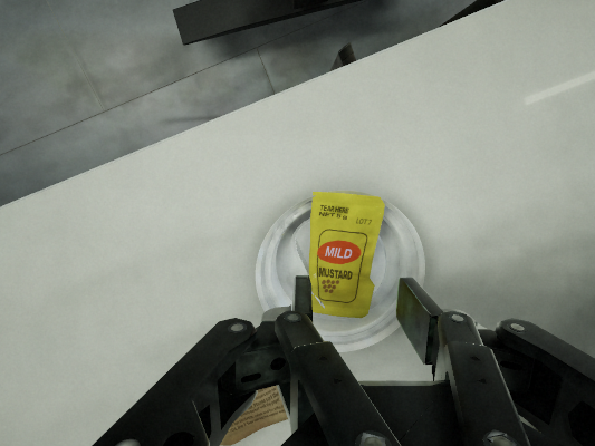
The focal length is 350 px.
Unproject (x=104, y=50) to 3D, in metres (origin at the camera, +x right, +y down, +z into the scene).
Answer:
(-0.519, -0.466, 0.968)

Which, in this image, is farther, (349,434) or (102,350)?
(102,350)

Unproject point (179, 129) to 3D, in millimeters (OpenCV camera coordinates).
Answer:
(-337, -267, 1017)

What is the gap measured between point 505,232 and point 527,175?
0.114 feet

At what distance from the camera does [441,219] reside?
20.0cm

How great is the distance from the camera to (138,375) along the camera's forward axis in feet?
0.734

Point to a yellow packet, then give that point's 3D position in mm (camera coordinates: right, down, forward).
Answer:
(333, 217), at (19, -3, 180)

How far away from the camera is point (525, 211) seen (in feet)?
0.652

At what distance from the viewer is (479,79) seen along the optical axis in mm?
181

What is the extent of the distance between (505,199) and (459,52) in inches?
3.35

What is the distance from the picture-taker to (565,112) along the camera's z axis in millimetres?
185

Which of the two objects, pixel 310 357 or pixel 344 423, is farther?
pixel 310 357

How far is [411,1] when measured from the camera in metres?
0.936

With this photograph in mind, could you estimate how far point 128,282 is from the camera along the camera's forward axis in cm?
20.8

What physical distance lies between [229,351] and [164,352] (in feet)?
0.456

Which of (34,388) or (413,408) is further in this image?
(34,388)

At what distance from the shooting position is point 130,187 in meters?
0.195

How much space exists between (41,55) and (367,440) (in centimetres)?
124.4
